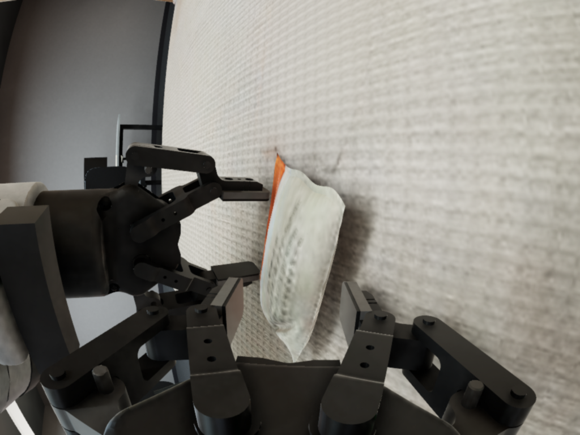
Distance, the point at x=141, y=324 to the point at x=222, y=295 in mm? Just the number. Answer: 41
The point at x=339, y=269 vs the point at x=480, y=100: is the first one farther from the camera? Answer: yep
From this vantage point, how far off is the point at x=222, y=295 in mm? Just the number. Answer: 124
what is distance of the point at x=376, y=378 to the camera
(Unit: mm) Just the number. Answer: 62
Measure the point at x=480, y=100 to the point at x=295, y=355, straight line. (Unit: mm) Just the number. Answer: 175
